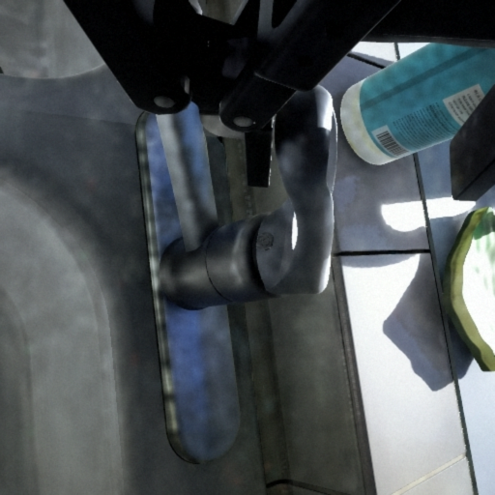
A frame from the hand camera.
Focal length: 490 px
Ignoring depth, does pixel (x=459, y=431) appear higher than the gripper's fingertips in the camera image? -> no
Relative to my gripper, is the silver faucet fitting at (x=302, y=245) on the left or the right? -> left
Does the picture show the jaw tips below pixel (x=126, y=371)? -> no
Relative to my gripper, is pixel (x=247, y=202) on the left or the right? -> left
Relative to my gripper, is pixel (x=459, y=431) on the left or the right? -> right
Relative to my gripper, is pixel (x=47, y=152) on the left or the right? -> left
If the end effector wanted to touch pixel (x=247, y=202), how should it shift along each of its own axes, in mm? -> left by 40 mm; up by 77 mm; forward by 212 mm
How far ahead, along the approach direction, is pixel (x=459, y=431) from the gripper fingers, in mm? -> approx. 248 mm
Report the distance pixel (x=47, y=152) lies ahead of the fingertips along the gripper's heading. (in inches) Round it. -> approx. 5 in
